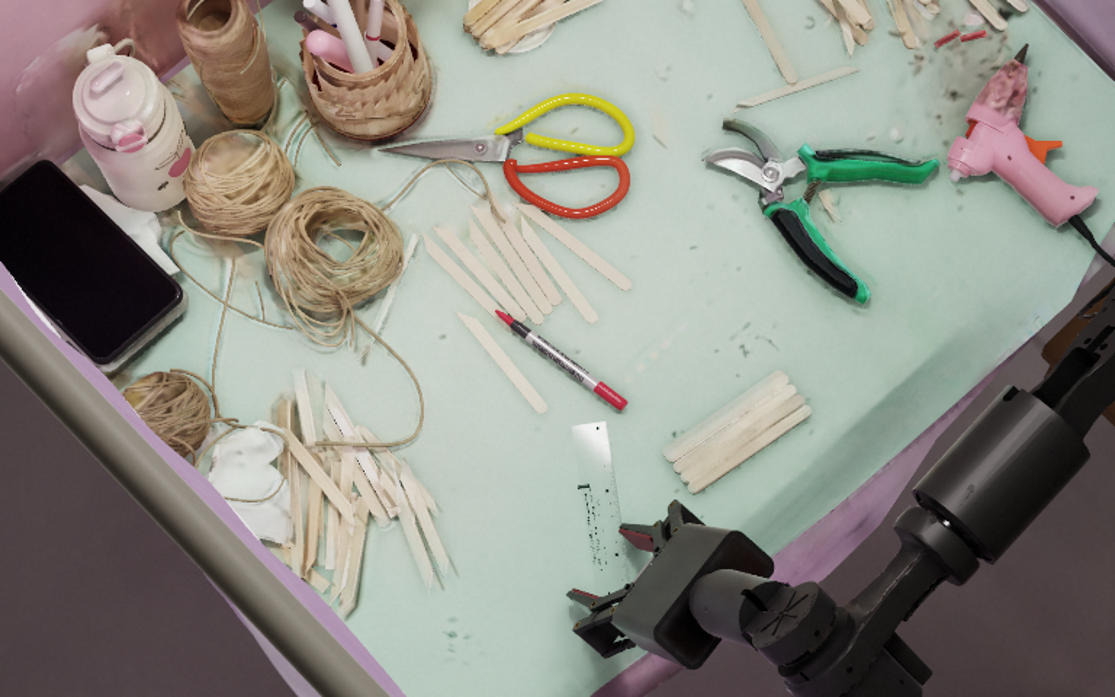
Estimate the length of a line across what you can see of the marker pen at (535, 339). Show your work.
Real size ≈ 10.0 cm
Endpoints: (495, 309), (596, 385)
Apparent size = √((596 − 495)² + (385 − 309)²) = 126 px
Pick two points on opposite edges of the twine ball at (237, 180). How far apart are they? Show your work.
Real size ≈ 8.3 cm
Endpoints: (202, 223), (271, 140)
Apparent size = √((271 − 202)² + (223 − 140)²) = 108 px
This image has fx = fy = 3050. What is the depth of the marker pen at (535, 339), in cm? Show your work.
Distance from the camera = focal length × real size ÷ apparent size = 3050 × 10.0 ÷ 126 = 242.1 cm
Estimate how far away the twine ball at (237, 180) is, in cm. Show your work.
Distance from the camera = focal length × real size ÷ apparent size = 3050 × 8.3 ÷ 108 = 234.4 cm
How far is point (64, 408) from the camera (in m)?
1.47
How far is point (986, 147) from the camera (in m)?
2.37
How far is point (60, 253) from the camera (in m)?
2.37
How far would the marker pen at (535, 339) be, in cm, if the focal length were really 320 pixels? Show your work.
Distance from the camera = focal length × real size ÷ apparent size = 320 × 10.0 ÷ 126 = 25.4 cm
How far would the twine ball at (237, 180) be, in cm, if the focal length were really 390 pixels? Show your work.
Distance from the camera = focal length × real size ÷ apparent size = 390 × 8.3 ÷ 108 = 30.0 cm
